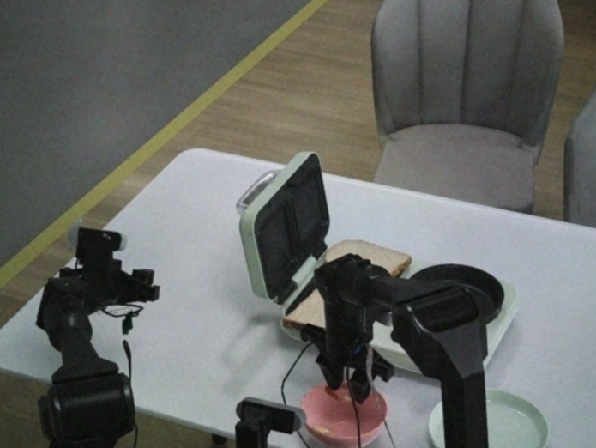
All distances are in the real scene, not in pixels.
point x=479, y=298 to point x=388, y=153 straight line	3.6 ft
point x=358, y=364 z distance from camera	6.2 ft
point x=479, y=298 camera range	7.3 ft
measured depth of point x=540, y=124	10.7 ft
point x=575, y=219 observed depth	9.4 ft
